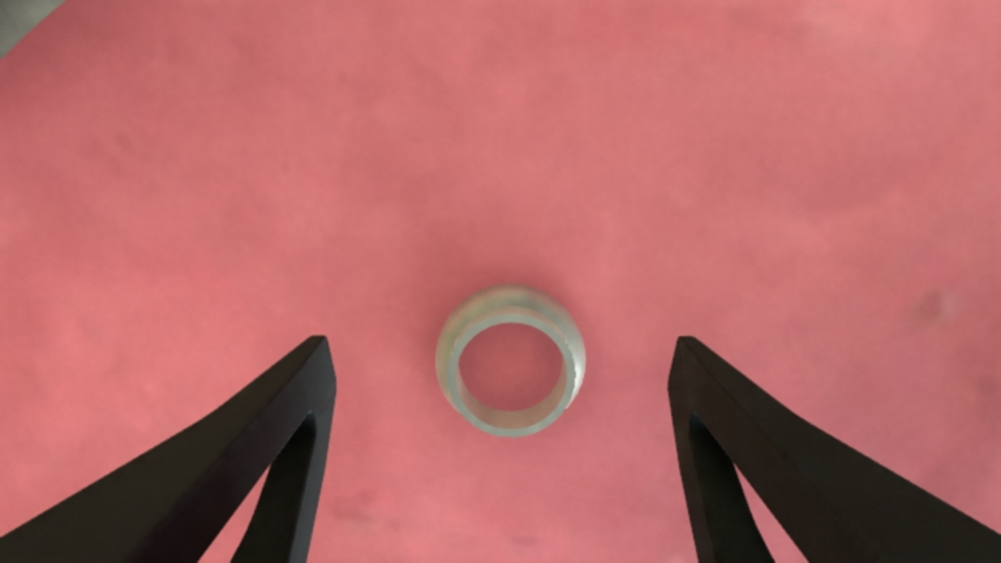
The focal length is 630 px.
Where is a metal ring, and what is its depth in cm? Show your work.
Pixel: (510, 297)
Opposite edges: (457, 306), (563, 411)
Size in the image = √((563 - 457)² + (411 - 306)²) = 149 px
Real size ≈ 3.6 cm
Distance from the camera = focal length · real size / size in the image = 630 · 3.6 / 149 = 15.2 cm
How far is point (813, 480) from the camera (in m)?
0.073
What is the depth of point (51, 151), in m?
0.157
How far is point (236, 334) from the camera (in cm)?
16.5
